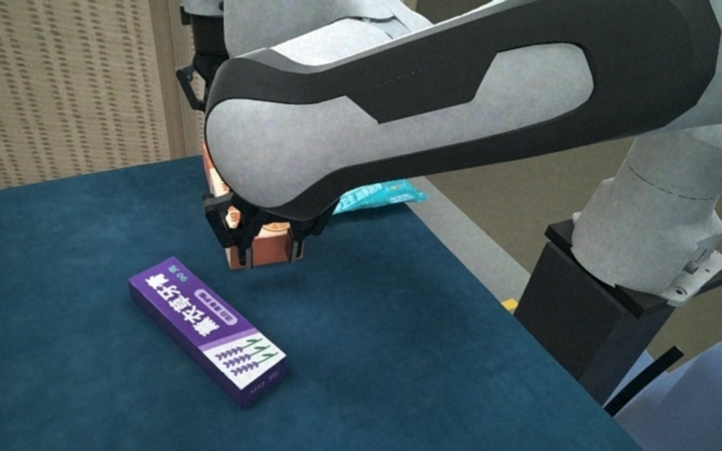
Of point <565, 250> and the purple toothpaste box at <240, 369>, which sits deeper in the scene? point <565, 250>
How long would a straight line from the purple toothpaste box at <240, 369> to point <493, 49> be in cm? 37.7 centimeters
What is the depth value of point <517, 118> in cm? 20.2 centimeters
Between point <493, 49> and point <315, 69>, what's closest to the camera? point <493, 49>
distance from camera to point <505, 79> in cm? 19.6 centimeters
